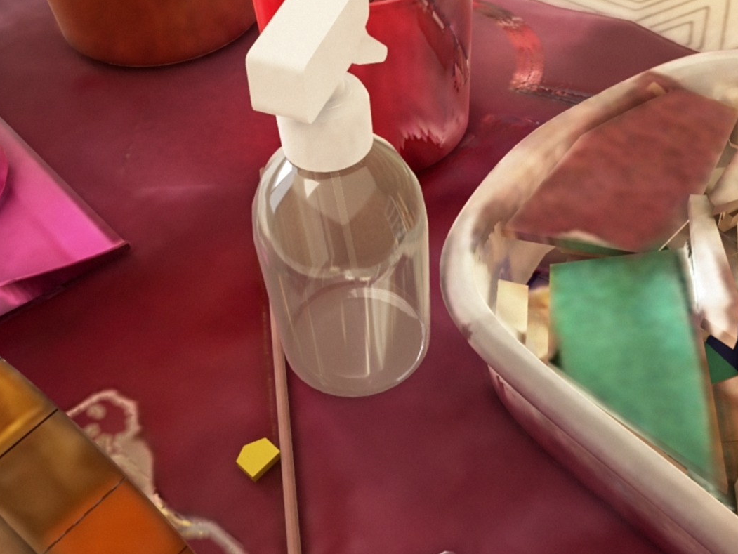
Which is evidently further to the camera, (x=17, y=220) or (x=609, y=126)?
(x=17, y=220)

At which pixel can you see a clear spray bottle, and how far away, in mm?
(347, 282), 261 mm

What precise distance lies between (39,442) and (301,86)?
0.104 m

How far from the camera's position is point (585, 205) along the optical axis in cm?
30.3

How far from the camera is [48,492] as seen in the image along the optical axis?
7.26 inches

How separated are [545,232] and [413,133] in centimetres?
9.6

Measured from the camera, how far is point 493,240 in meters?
0.295

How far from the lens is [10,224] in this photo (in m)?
0.387

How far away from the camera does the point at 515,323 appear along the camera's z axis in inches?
11.02

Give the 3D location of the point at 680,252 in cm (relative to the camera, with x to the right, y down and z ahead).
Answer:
(10.7, -0.8, 29.0)

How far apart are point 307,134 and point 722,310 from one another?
0.467 ft

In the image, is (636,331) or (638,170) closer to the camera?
(636,331)

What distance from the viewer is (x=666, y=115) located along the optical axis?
32.5 cm

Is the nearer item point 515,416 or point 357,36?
point 357,36

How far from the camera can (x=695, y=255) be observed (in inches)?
11.20

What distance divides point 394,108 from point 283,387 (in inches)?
4.95

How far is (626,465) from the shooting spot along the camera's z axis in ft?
0.733

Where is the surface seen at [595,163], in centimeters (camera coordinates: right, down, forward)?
(8.4, -4.2, 31.2)
